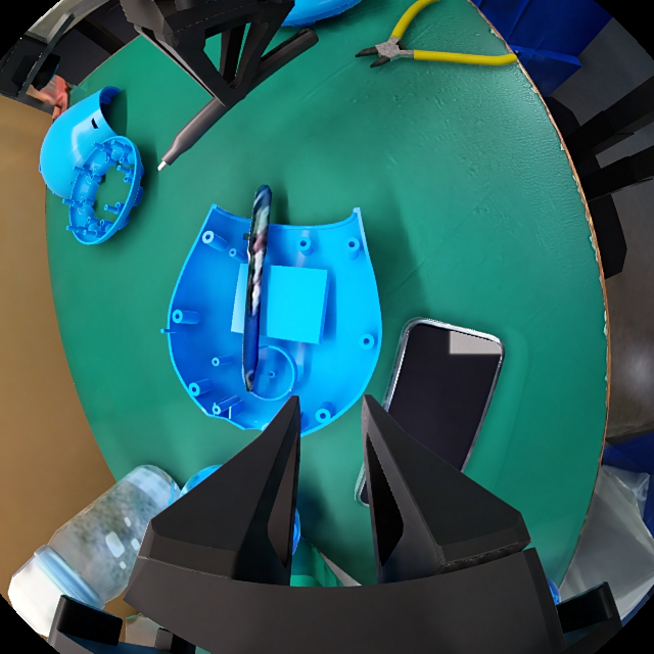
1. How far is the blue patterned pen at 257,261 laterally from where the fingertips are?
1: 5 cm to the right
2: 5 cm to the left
2: 5 cm to the left
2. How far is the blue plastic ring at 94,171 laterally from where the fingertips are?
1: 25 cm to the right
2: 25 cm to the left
2: 25 cm to the left
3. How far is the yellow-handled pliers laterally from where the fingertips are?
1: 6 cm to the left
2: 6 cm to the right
2: 6 cm to the right
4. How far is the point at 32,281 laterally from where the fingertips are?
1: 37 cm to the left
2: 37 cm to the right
1: 37 cm to the left
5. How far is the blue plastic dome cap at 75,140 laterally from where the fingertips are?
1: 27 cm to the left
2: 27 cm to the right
1: 27 cm to the left
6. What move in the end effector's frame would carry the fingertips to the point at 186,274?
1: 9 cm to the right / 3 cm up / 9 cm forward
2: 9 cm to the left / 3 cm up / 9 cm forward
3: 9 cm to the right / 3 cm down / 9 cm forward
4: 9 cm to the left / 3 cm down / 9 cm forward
2: 9 cm to the left / 3 cm up / 9 cm forward
